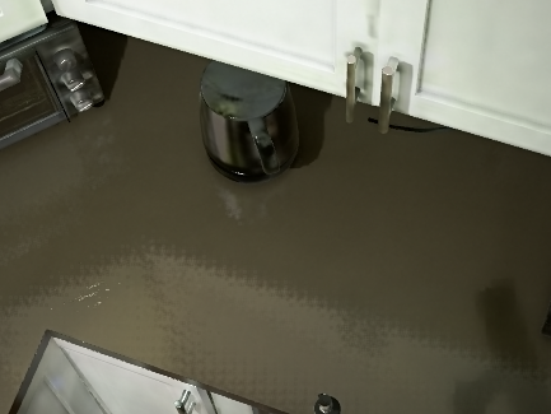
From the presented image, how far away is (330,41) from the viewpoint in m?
1.533

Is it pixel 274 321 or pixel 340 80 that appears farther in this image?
pixel 274 321

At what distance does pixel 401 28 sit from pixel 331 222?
65.6 centimetres

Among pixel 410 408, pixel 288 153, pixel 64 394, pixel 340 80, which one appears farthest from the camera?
pixel 64 394

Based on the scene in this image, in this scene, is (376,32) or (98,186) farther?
(98,186)

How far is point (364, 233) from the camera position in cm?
203.1

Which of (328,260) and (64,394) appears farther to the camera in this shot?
(64,394)

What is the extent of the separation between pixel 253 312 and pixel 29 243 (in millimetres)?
404

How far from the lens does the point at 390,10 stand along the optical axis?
1.407m

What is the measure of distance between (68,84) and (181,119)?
227mm

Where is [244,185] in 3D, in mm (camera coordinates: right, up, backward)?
(-52, 37, -2077)

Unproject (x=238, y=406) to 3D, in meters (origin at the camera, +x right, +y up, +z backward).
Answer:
(-0.065, -0.351, -2.129)

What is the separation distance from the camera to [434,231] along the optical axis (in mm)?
2028

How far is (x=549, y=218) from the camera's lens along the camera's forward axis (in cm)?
202.8

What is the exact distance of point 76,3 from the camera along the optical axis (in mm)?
1654

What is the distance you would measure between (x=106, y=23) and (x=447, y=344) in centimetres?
74.8

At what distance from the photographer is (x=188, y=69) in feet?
7.135

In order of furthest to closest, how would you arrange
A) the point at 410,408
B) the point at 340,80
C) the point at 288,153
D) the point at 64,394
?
the point at 64,394
the point at 288,153
the point at 410,408
the point at 340,80

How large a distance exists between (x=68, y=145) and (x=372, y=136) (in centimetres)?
53.4

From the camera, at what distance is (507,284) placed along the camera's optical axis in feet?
6.510

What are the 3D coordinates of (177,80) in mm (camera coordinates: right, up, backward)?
(-176, 226, -2166)

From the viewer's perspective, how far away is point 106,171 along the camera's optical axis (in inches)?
82.63

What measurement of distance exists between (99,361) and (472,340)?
0.650m
